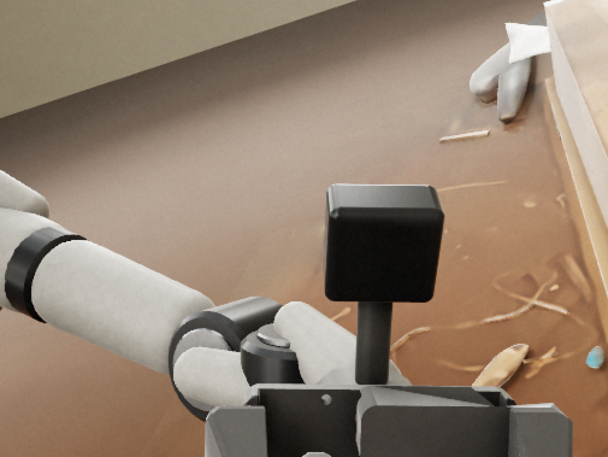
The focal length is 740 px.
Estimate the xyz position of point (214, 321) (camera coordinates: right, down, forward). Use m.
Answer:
(-0.049, 0.051, 0.409)

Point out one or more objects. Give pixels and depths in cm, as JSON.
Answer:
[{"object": "pointed wood chip", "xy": [489, 375], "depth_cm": 76.9}]

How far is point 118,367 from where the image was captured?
1.099 metres

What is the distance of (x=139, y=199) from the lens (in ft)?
6.364

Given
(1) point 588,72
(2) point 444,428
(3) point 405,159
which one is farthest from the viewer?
(3) point 405,159

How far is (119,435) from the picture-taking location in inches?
36.51

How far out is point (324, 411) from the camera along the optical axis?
28.4 cm

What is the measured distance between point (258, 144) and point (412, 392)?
71.05 inches

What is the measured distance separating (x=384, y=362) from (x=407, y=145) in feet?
4.370

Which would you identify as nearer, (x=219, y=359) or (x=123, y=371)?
(x=219, y=359)

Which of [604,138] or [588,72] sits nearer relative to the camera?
[604,138]

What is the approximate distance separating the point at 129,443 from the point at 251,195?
813 mm

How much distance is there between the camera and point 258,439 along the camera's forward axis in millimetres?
243

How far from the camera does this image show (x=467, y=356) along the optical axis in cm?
83.8

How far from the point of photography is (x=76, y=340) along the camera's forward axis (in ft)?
4.064

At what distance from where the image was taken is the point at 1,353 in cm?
129.5

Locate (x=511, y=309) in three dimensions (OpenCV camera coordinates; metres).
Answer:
(0.246, 0.095, 0.894)

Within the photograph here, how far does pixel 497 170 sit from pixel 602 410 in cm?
66.4
